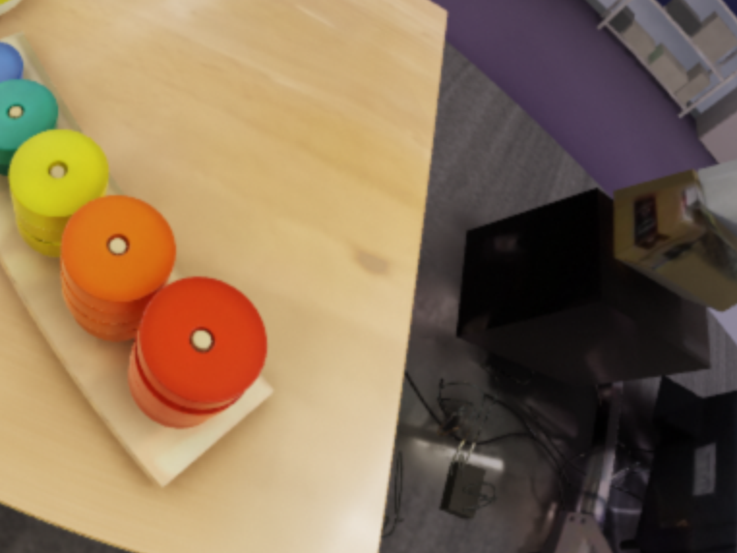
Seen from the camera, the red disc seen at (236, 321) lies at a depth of 14.7 cm.
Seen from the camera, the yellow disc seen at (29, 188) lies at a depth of 14.9 cm.
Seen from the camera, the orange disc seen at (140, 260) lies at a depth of 15.0 cm.
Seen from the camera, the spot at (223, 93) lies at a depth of 26.2 cm.
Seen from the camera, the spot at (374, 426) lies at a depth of 22.5 cm.
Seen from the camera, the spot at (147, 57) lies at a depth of 24.7 cm.
